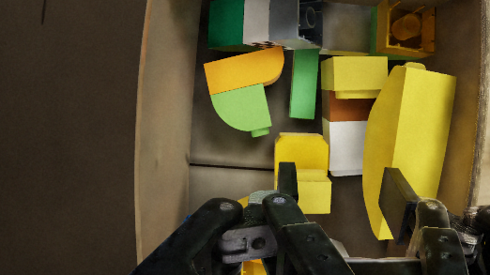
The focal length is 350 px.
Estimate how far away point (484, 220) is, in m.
0.116
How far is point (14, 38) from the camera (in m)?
0.081
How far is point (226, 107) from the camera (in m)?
0.207
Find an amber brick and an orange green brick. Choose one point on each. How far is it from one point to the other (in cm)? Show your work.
Amber brick: at (397, 34), depth ≈ 20.1 cm
Orange green brick: at (237, 77), depth ≈ 20.6 cm
Offset in the image plane ≈ 10.0 cm
Depth offset = 20.6 - 20.1 = 0.5 cm
Straight-line distance = √(offset in the image plane² + depth offset²) = √(10.0² + 0.5²) = 10.0 cm
